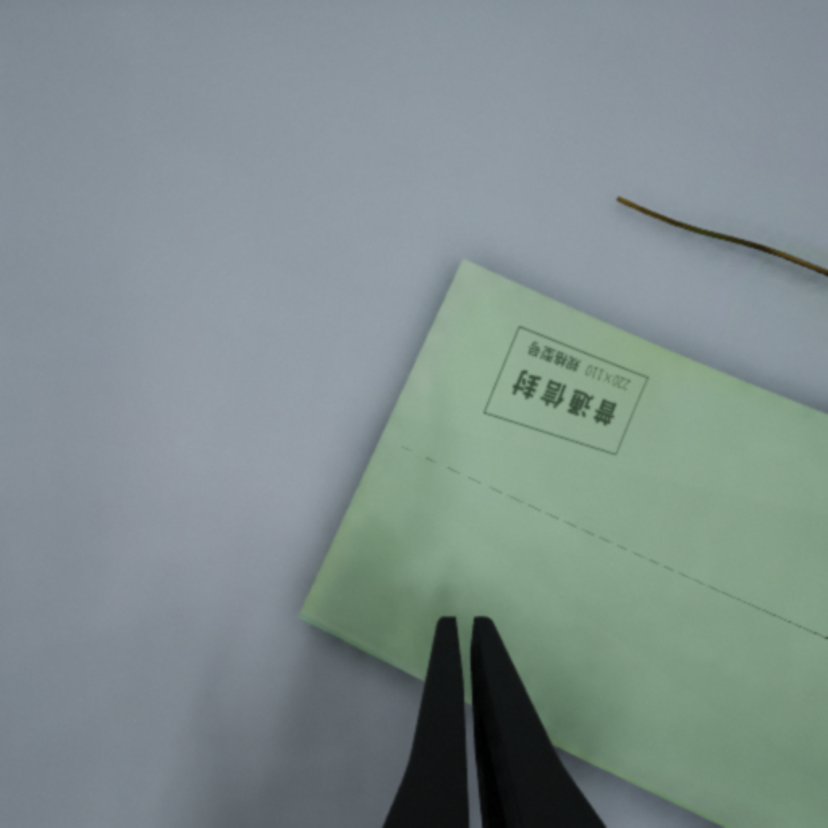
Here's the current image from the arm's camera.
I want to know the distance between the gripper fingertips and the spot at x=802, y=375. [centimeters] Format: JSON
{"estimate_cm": 12.2}

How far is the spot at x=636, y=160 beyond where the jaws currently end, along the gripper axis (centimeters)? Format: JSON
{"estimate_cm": 10.7}

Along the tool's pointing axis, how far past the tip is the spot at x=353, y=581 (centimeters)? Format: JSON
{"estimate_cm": 2.9}

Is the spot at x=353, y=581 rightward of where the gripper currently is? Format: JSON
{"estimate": false}

